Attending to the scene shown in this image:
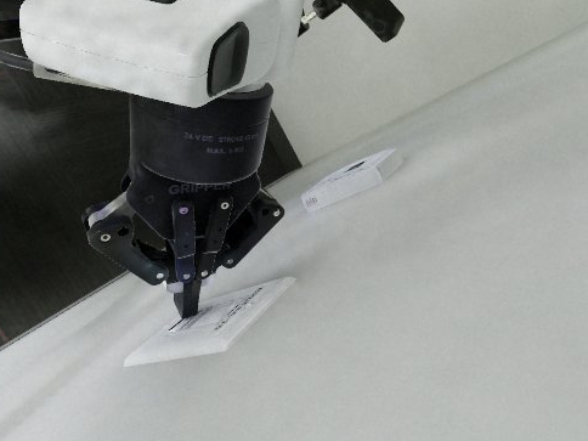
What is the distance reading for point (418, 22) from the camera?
5.125ft

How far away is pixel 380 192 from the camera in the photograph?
0.40m

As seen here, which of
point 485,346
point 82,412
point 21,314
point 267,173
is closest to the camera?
point 485,346

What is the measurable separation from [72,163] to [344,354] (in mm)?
1424

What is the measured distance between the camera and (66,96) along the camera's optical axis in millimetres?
1384

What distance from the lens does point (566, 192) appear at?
181 millimetres

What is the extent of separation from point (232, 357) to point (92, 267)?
124.4 centimetres

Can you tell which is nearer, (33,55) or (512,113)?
(33,55)

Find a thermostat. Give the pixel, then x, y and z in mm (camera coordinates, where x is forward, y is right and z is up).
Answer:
[323, 193], at (495, 37, 33)

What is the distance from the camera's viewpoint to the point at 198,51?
0.410 ft

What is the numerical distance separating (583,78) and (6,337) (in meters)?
1.33

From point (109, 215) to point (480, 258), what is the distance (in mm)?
190

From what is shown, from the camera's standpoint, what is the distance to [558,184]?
0.19m

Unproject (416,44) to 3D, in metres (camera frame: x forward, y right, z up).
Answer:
(1.598, 0.491, 0.709)

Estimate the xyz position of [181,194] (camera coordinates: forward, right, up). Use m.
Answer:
(0.232, -0.065, 0.015)

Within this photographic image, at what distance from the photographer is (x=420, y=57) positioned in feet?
5.28

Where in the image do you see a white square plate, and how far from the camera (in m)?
(219, 317), 0.253 m

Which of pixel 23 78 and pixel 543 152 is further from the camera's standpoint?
pixel 23 78

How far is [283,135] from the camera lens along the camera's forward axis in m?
2.09
